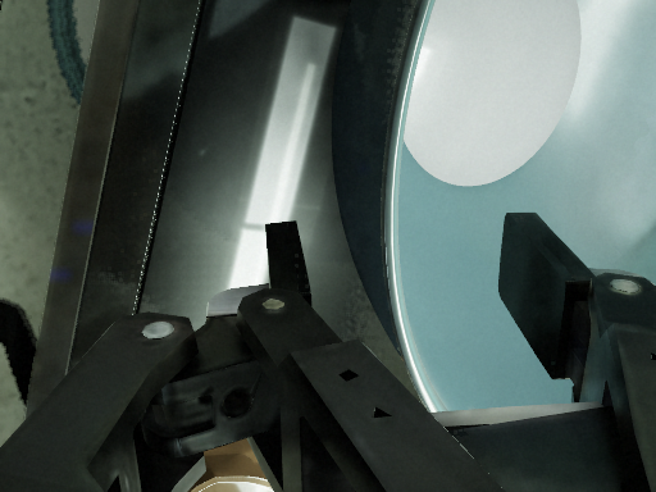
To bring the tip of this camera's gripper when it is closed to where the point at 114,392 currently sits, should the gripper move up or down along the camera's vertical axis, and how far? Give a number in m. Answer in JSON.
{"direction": "down", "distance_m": 0.018}

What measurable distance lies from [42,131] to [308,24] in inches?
5.15

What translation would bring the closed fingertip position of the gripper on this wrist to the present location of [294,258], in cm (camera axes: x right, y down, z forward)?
(-2.3, 0.1, -2.8)

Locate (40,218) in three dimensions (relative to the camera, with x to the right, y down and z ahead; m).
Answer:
(-0.127, -0.012, 0.327)

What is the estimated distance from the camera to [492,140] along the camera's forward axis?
1.213 feet

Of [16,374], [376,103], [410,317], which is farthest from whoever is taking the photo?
[16,374]

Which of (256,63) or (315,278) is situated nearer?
(256,63)

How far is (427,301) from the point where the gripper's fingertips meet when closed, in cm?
16.1

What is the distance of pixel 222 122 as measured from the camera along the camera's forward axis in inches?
11.82

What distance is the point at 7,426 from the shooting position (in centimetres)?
35.0

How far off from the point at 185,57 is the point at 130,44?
0.021 m

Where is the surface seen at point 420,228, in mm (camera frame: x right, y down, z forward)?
(44, -8, 350)

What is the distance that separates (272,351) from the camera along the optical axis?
10.9cm

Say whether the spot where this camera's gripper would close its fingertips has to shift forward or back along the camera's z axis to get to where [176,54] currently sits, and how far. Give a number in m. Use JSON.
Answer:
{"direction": "forward", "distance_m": 0.106}

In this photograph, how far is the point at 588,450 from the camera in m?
0.093

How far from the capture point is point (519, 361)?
345mm

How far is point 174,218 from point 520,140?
0.185m

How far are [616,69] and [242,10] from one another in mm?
209

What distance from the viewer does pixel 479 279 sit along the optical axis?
1.194 feet

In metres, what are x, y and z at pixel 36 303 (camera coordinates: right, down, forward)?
(-0.126, 0.025, 0.321)

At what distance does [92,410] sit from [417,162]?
0.274 m

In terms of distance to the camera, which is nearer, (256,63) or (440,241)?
(256,63)

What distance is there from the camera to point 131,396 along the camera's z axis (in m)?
0.100

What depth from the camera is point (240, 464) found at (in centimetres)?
31.0

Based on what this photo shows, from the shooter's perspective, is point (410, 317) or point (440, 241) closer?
point (410, 317)

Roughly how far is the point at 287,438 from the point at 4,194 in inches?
13.38

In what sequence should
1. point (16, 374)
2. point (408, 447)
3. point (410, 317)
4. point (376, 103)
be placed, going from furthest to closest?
point (16, 374)
point (410, 317)
point (376, 103)
point (408, 447)
